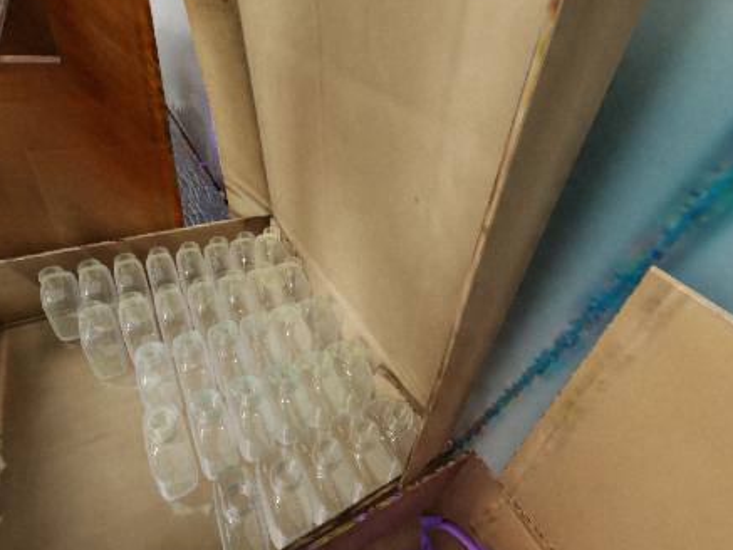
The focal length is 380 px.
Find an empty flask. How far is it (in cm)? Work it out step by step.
Position in the image: (180, 463)
Edge pixels: (157, 404), (181, 496)
Span in pixels = √((181 - 157)² + (496 - 404)²) = 95 px
Actual span ≈ 4.2 cm
Distance from the camera = focal length · actual span / span in pixels = 380 · 4.2 / 95 = 16.8 cm
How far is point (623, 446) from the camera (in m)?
0.09
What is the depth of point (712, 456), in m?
0.07
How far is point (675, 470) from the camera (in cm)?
7.9
